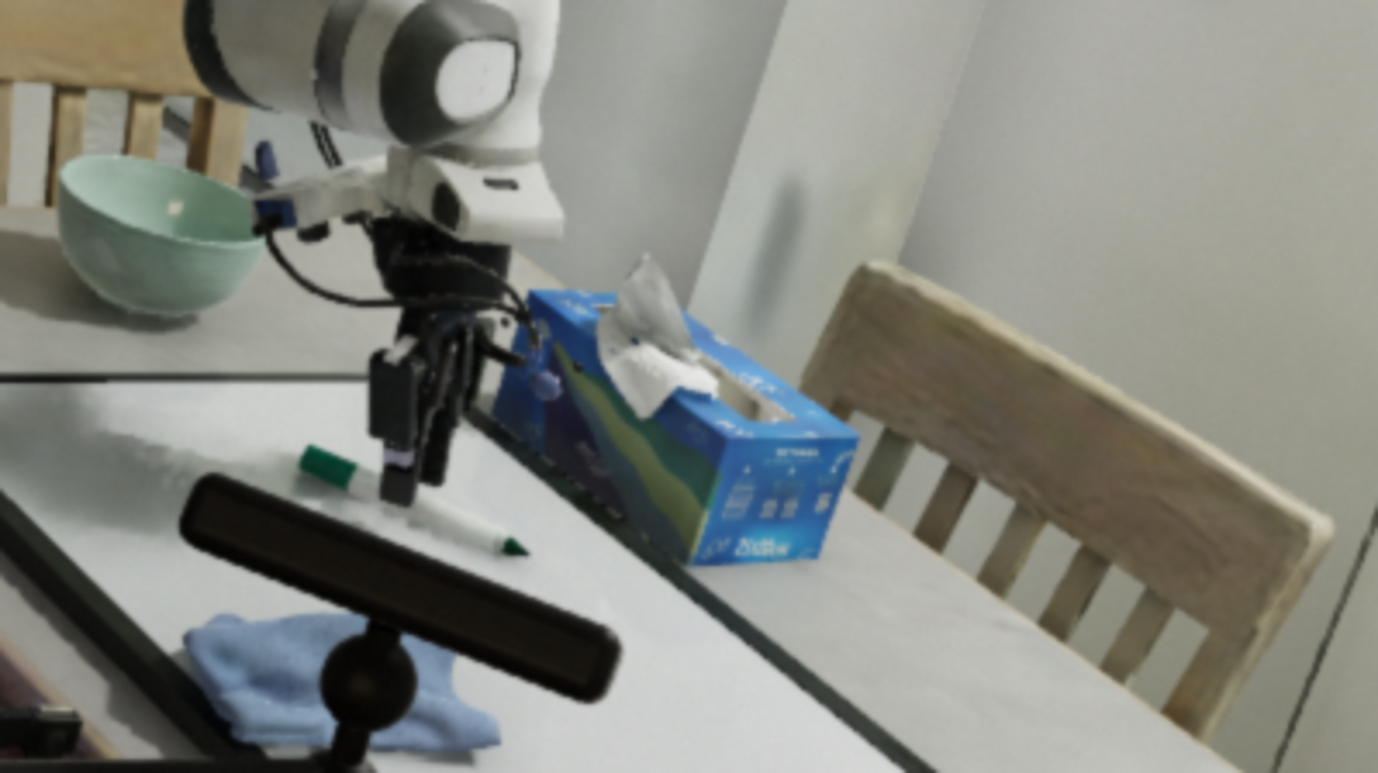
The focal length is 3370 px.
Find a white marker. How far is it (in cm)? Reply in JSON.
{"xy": [488, 533], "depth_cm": 203.8}
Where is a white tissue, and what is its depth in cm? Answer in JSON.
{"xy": [640, 288], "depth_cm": 222.0}
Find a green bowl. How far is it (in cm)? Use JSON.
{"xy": [198, 257], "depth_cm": 222.9}
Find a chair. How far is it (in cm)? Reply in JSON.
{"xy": [937, 350], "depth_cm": 241.0}
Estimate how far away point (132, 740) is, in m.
1.73
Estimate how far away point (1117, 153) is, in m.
3.78
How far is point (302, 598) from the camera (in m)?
1.91
